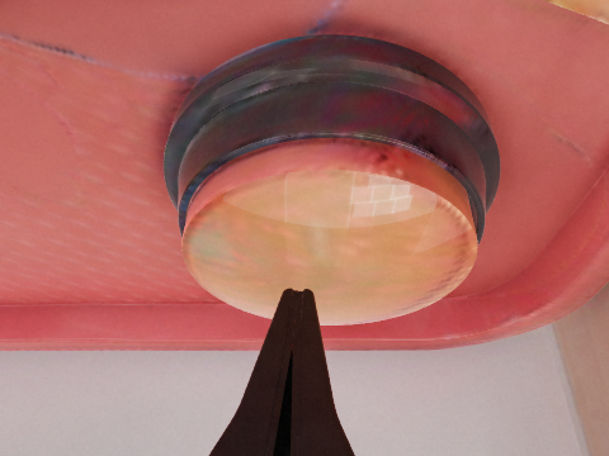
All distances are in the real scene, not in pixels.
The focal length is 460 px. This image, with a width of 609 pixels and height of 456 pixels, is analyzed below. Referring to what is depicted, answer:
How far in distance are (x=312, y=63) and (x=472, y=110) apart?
0.120 ft

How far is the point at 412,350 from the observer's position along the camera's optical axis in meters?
0.20

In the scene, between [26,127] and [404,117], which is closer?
[404,117]

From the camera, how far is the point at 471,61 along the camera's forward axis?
0.10 meters

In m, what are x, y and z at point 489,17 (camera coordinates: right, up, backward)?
(0.037, 0.043, -0.090)

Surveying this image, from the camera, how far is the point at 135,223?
0.504 feet

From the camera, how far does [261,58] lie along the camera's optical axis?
3.72 inches

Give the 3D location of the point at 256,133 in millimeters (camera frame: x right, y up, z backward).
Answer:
(-9, 18, -91)

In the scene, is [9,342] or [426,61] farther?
[9,342]

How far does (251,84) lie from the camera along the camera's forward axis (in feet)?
0.31

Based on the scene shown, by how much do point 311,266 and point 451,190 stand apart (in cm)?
3.4

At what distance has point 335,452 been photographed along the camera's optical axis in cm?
6.7

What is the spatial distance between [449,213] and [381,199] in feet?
0.05

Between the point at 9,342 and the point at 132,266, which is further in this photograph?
the point at 9,342

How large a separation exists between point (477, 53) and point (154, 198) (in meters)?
0.10

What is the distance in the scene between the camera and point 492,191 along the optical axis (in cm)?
11.8

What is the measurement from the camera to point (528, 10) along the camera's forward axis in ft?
0.29
